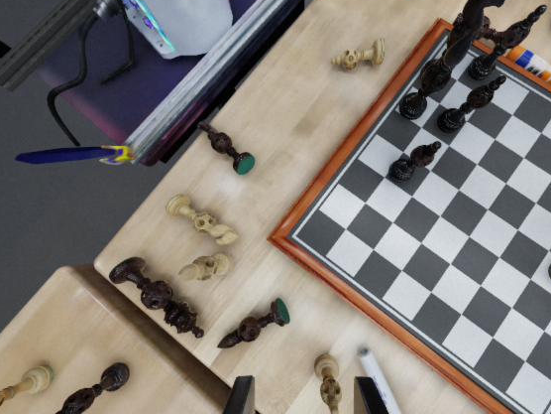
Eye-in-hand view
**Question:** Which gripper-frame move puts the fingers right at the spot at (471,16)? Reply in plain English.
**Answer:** For the tool tip to get to the spot at (471,16), move it 0.160 meters to the right, 0.256 meters up and 0.124 meters forward.

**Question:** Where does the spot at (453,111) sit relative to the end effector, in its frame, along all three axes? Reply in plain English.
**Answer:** In the end effector's own frame, reaching the spot at (453,111) takes a move of 0.178 meters to the right, 0.188 meters up and 0.163 meters forward.

